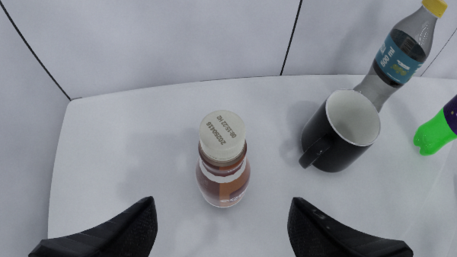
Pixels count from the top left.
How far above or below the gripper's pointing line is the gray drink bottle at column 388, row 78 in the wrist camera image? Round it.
8 cm up relative to the gripper axis.
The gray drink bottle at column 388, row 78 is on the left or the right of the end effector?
Should be right.
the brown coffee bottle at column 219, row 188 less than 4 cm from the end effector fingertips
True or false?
False.
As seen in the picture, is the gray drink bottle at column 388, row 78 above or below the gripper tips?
The gray drink bottle at column 388, row 78 appears above the gripper tips in the picture.
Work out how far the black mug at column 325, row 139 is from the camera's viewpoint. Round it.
The depth is 24 cm.
